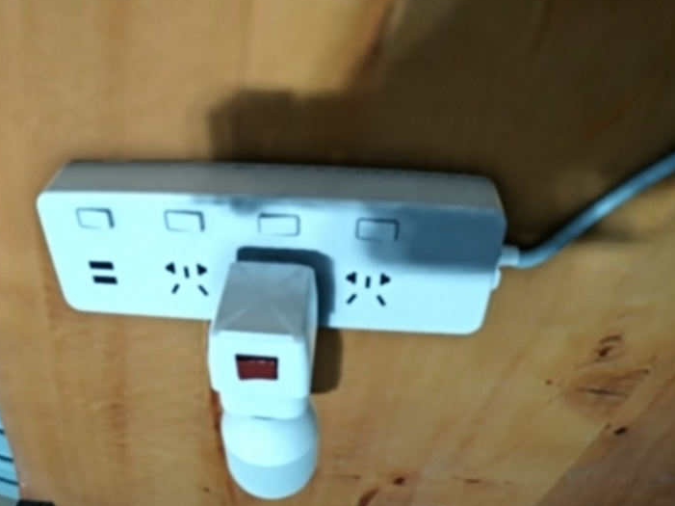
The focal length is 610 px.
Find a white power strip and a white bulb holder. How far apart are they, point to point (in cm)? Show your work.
White power strip: pixel (105, 239), depth ≈ 26.9 cm
White bulb holder: pixel (275, 352), depth ≈ 22.6 cm
Difference in the image plane ≈ 9.3 cm
Depth difference = 26.9 − 22.6 = 4.3 cm
Straight-line distance = √(difference in the image plane² + depth difference²) = √(9.3² + 4.3²) = 10.2 cm
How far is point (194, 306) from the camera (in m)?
0.29
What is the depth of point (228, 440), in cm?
28.1
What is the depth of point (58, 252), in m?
0.28
